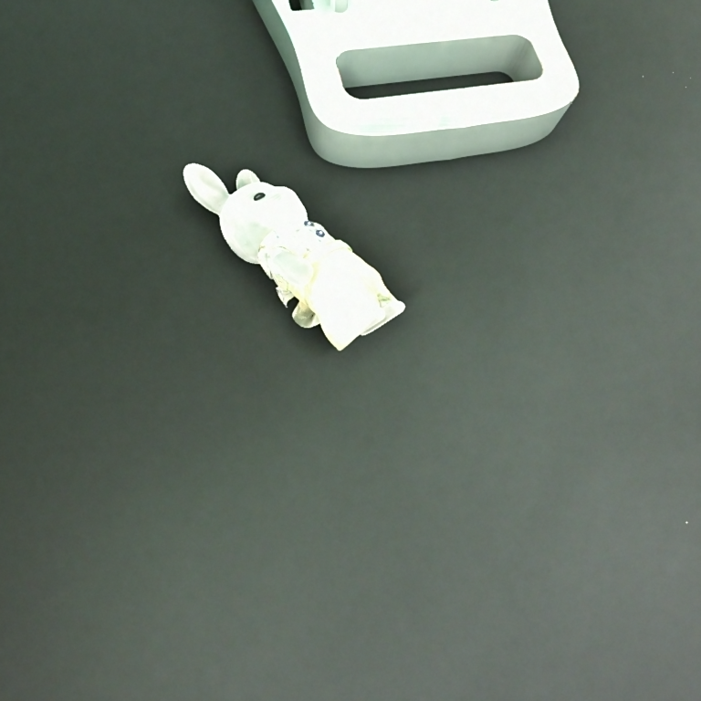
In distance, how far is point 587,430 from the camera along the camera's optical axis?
0.193 meters

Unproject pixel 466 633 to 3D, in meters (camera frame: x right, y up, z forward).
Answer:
(0.041, -0.101, 0.166)

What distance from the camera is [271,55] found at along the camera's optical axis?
0.762 ft

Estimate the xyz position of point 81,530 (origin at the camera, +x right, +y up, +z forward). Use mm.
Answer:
(-94, -63, 163)

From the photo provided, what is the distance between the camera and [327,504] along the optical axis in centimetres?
17.4

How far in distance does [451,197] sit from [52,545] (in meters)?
0.212

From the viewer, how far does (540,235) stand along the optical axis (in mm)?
218

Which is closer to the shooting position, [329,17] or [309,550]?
[309,550]

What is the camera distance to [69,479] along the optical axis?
168 millimetres

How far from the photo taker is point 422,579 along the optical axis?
17.0 cm

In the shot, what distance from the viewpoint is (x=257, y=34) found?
9.25 inches

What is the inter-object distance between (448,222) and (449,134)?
0.123 feet

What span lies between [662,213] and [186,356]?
0.232 m

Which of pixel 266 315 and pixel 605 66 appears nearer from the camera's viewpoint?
pixel 266 315

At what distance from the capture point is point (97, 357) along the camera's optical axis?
18.1 cm

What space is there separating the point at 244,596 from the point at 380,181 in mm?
180

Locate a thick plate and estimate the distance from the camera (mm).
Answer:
(412, 32), 217 mm

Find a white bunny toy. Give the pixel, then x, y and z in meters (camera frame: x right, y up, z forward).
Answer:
[305, 252], at (-0.016, 0.036, 0.170)

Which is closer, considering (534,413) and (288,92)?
(534,413)
